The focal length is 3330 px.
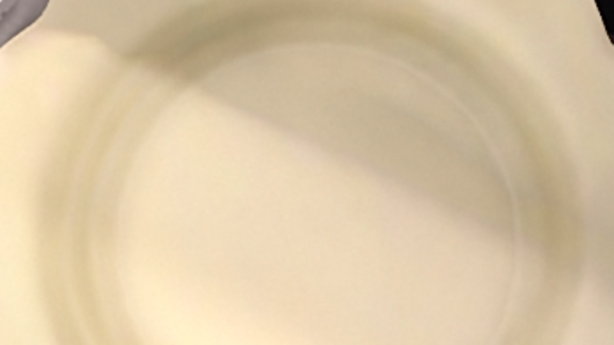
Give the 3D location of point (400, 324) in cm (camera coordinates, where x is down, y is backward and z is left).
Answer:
(2.0, -43.4, -1.2)

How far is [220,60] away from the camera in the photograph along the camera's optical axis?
17.30 inches

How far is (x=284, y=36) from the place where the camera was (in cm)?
44.0

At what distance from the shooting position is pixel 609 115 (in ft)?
1.418

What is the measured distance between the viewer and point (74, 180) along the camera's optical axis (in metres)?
0.432

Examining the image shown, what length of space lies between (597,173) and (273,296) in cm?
4.5

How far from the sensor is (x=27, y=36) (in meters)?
0.432

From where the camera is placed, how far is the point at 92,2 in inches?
17.06

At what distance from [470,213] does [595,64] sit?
26 mm

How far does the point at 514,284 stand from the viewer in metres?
0.435

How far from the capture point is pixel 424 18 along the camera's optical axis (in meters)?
0.437

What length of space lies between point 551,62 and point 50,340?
7.4 centimetres

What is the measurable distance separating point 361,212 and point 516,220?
20mm

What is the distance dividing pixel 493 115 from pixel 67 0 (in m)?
0.058

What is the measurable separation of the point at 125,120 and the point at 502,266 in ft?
0.173

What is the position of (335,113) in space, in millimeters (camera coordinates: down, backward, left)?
(-8, -439, -4)

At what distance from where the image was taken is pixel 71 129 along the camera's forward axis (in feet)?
1.416

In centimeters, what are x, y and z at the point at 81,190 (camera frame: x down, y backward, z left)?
(0.2, -43.3, 2.9)
